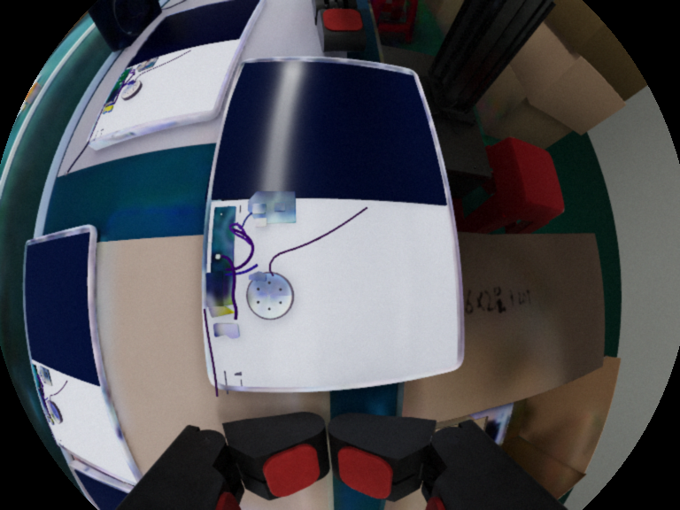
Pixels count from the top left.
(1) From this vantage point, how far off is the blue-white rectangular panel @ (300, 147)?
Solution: Approximately 14.3 centimeters.
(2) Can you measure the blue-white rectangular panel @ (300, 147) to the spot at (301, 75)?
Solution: Straight line: 7.4 centimeters.
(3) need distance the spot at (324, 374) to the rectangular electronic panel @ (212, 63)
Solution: 27.6 centimeters or so.
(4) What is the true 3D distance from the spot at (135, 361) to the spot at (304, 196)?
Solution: It comes to 17.5 centimeters.
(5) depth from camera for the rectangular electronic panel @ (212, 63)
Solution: The rectangular electronic panel @ (212, 63) sits about 15.7 centimeters away.
